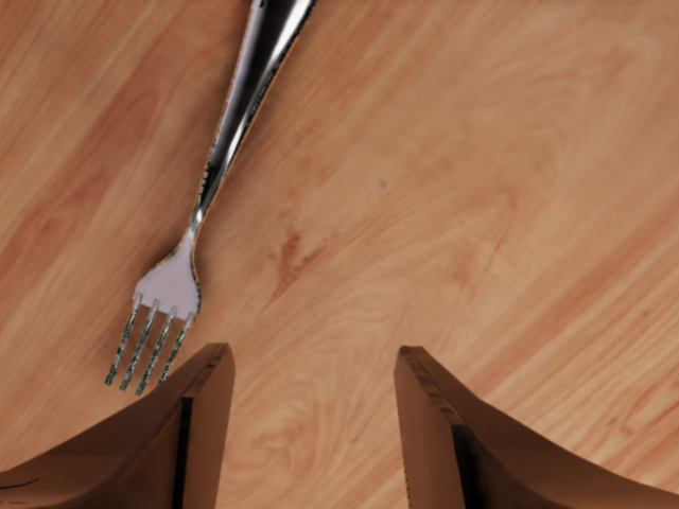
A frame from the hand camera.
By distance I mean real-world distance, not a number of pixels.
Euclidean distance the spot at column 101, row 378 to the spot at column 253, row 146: 4 inches
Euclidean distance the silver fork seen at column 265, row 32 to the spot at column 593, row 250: 5 inches
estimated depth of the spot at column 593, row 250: 8 inches
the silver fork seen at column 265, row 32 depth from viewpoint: 7 inches
